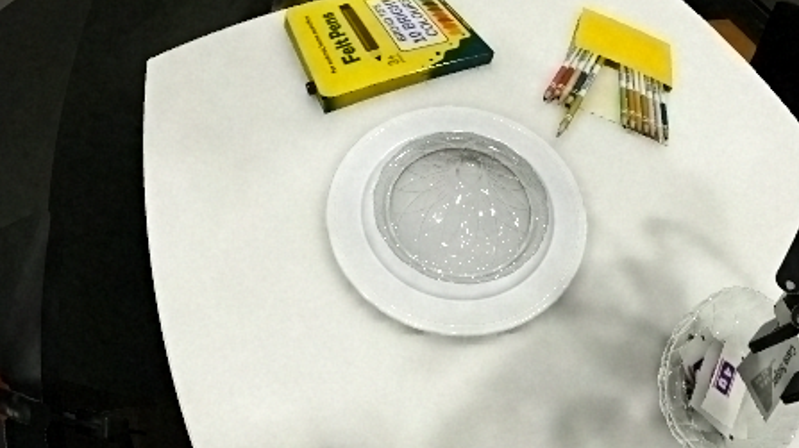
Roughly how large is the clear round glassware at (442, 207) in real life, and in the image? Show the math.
True size ≈ 12.5 cm
Endpoints: (373, 207), (548, 207)
Size in the image = 548 − 373 = 175 px
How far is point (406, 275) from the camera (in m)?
0.28
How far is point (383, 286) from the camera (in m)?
0.26
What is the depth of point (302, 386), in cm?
23.8
